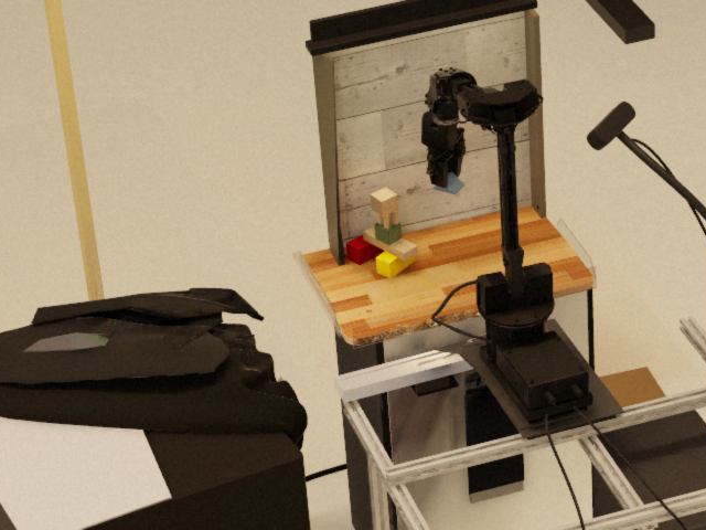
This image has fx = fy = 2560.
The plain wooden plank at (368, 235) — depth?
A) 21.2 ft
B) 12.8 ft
B
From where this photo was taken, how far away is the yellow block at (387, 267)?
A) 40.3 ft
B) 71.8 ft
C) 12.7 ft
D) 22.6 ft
C
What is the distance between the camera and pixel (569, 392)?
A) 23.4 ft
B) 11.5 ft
B
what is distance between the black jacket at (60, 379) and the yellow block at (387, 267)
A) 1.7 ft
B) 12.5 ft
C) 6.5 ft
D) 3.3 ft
A
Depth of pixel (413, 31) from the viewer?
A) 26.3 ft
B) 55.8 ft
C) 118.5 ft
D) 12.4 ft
D
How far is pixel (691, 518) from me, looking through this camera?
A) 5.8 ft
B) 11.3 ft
B
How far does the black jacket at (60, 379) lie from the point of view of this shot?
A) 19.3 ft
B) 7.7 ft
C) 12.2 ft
C
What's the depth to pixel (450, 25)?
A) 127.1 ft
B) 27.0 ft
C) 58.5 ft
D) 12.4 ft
D
